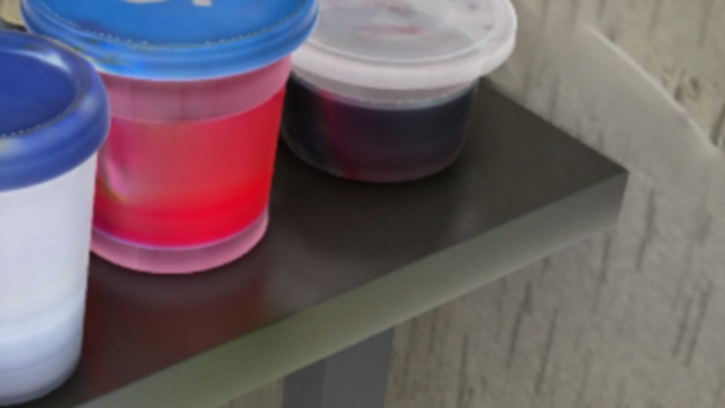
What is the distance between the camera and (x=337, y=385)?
626 millimetres

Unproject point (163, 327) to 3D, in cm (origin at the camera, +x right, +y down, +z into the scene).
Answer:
(-6.7, 4.1, 46.0)

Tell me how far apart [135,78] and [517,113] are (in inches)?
8.69

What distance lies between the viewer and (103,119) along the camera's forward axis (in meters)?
0.383

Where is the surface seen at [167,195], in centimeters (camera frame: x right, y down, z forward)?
(-6.5, -0.3, 46.0)

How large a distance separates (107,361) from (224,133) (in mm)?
83

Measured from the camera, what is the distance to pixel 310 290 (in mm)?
483

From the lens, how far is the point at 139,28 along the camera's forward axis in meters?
0.430

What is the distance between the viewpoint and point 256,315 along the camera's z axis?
0.469 m

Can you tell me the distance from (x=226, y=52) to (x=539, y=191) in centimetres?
17.2

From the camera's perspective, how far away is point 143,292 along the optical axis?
1.554 feet

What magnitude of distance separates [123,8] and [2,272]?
0.102 m

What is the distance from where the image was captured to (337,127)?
1.731 feet

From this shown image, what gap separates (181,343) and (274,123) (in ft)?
0.268

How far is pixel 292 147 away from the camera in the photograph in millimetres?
552

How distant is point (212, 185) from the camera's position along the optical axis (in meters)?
0.463

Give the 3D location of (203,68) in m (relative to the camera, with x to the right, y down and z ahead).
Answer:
(-0.049, -0.042, 0.421)
